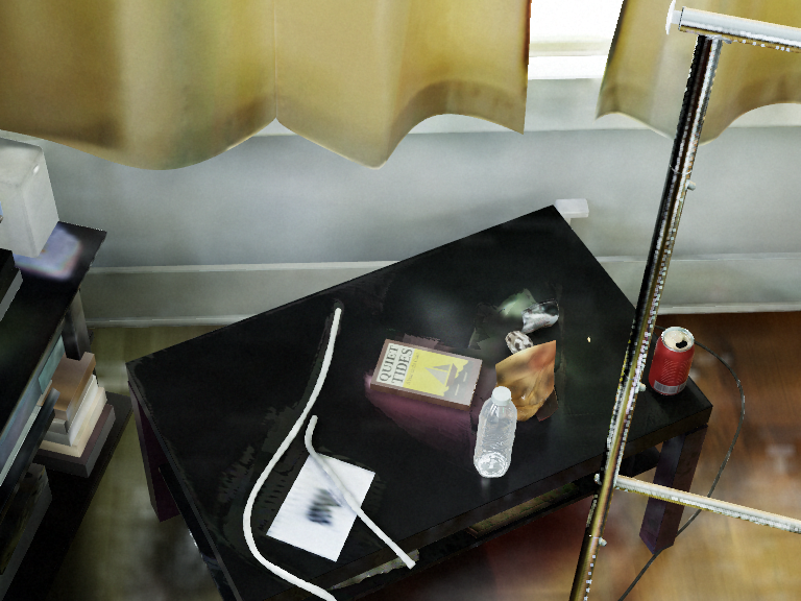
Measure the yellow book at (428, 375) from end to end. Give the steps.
Physical size ≈ 17.9 cm
Opposite edges: (377, 364), (476, 386)
Apparent size = √((476 − 377)² + (386 − 364)²) = 101 px
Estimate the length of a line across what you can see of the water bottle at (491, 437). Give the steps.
Physical size ≈ 6.1 cm
Opposite edges: (476, 436), (513, 440)
Apparent size = √((513 − 476)² + (440 − 436)²) = 37 px
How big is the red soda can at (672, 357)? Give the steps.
Physical size ≈ 12.6 cm
Opposite edges: (664, 394), (680, 327)
Apparent size = √((680 − 664)² + (394 − 327)²) = 69 px
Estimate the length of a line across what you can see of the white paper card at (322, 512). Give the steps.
Physical size ≈ 12.2 cm
Opposite edges: (287, 494), (350, 527)
Apparent size = √((350 − 287)² + (527 − 494)²) = 71 px
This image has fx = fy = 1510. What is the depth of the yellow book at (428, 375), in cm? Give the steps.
Distance = focal length × physical size / apparent size = 1510 × 17.9 / 101 = 267.6 cm
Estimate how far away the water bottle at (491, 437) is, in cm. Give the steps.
Distance = focal length × physical size / apparent size = 1510 × 6.1 / 37 = 248.9 cm
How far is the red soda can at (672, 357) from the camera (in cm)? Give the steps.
Distance = focal length × physical size / apparent size = 1510 × 12.6 / 69 = 275.7 cm
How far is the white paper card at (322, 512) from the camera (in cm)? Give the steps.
Distance = focal length × physical size / apparent size = 1510 × 12.2 / 71 = 259.5 cm
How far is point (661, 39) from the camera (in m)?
2.619
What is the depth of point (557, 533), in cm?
301.2
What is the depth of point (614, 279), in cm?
329.8
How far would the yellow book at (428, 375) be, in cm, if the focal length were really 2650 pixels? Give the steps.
Distance = focal length × physical size / apparent size = 2650 × 17.9 / 101 = 469.7 cm
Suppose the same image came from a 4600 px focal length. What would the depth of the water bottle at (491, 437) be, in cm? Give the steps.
Distance = focal length × physical size / apparent size = 4600 × 6.1 / 37 = 758.4 cm
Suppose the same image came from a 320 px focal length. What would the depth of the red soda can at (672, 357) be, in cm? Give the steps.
Distance = focal length × physical size / apparent size = 320 × 12.6 / 69 = 58.4 cm
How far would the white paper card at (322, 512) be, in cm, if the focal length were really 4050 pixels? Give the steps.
Distance = focal length × physical size / apparent size = 4050 × 12.2 / 71 = 695.9 cm
